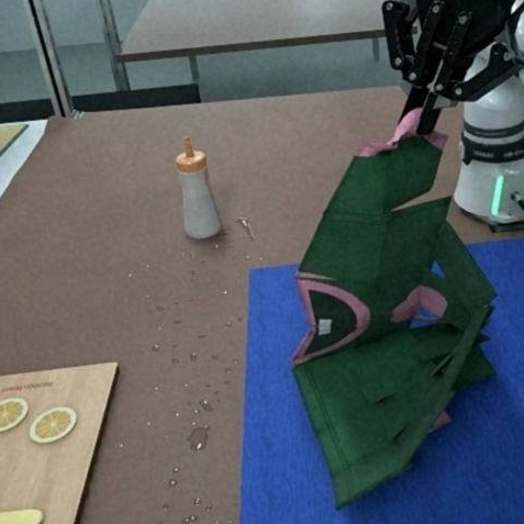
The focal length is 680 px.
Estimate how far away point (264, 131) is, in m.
1.704
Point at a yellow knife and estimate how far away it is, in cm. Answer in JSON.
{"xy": [14, 520], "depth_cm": 75.8}
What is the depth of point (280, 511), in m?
0.653
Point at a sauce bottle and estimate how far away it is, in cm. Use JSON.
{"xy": [194, 190], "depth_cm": 124.0}
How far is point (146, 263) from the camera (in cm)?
122.6
